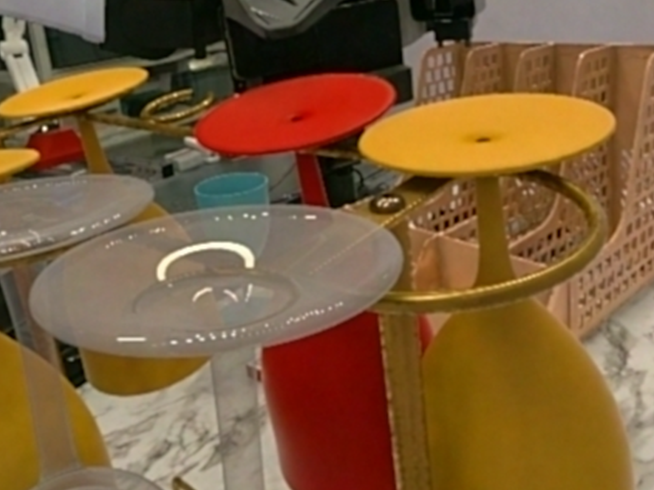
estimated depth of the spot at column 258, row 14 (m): 0.285
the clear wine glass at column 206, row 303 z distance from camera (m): 0.117
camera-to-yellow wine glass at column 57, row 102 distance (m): 0.337
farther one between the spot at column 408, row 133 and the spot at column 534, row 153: spot at column 408, row 133
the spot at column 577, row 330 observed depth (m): 0.694
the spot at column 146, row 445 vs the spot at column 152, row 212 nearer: spot at column 152, row 212
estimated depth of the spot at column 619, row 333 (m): 0.715
